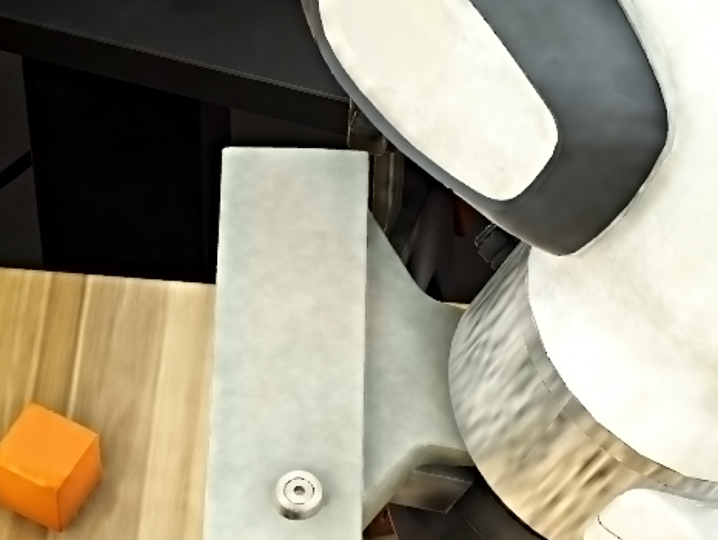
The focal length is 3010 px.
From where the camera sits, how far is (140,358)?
99.3 centimetres

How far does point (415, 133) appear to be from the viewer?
66.3cm

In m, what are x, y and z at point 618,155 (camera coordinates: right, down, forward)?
(0.055, -0.024, 0.636)

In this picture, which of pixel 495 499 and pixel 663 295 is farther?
pixel 495 499

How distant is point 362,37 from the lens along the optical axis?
66.2 cm

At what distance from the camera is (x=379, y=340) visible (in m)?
0.729

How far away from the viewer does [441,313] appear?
2.434 feet

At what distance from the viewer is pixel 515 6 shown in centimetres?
63.0

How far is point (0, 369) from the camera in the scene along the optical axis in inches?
38.94

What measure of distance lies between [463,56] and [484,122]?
1.5 cm

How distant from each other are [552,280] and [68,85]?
0.527 metres

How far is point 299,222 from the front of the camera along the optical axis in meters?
0.741

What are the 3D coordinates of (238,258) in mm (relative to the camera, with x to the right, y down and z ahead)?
(-29, -3, 735)

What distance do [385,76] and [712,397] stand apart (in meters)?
0.102

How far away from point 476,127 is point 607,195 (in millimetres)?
32
